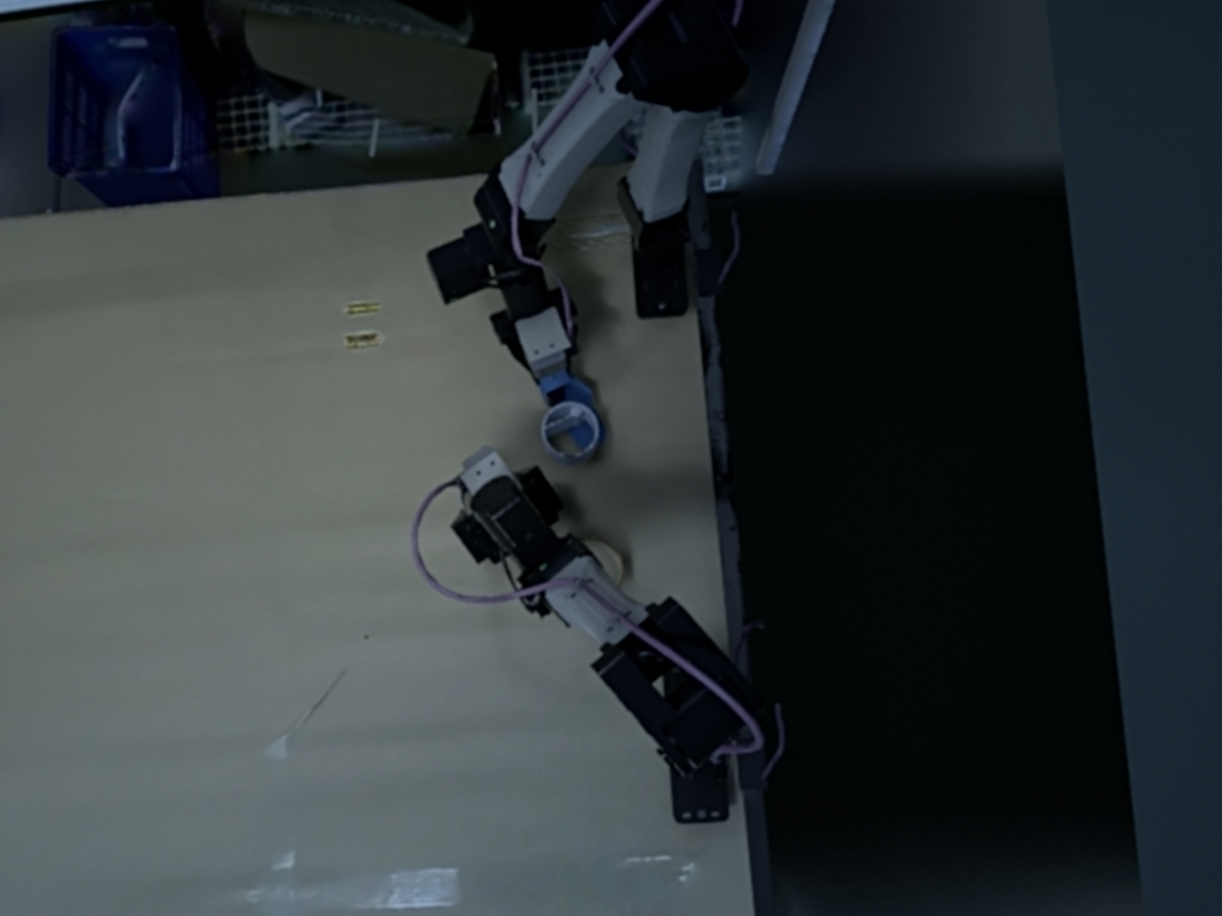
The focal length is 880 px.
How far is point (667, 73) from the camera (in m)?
0.77
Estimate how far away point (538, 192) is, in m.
0.90
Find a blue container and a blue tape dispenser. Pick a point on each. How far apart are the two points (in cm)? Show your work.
Blue container: pixel (144, 102), depth ≈ 207.5 cm
Blue tape dispenser: pixel (571, 395), depth ≈ 119.6 cm
Offset across the image ≈ 130.7 cm
Depth offset = 207.5 − 119.6 = 87.9 cm
Total distance = √(offset across the image² + depth offset²) = √(130.7² + 87.9²) = 157.5 cm
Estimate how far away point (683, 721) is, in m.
0.72
